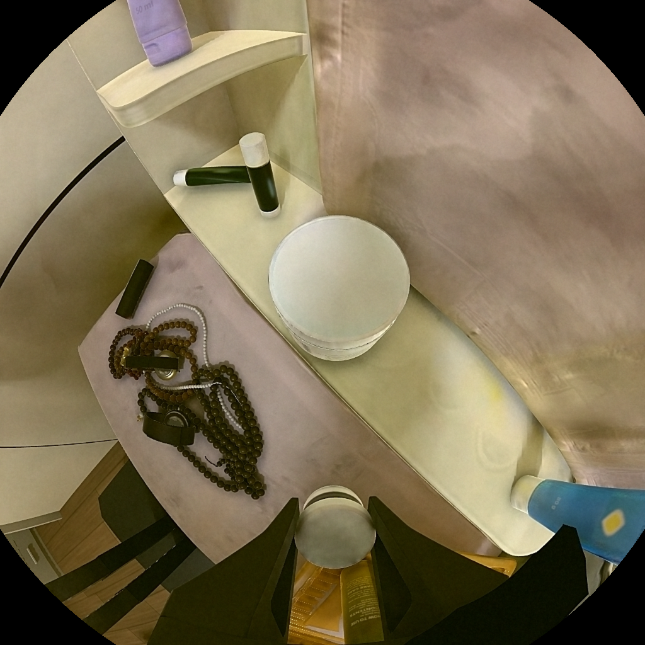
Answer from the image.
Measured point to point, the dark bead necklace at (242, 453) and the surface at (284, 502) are 0.065m apart.
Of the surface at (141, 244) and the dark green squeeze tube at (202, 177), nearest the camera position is the dark green squeeze tube at (202, 177).
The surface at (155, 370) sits 0.242m from the camera.
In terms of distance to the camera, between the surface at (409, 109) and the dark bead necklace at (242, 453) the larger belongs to the dark bead necklace at (242, 453).
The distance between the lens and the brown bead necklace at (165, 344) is 0.251m.
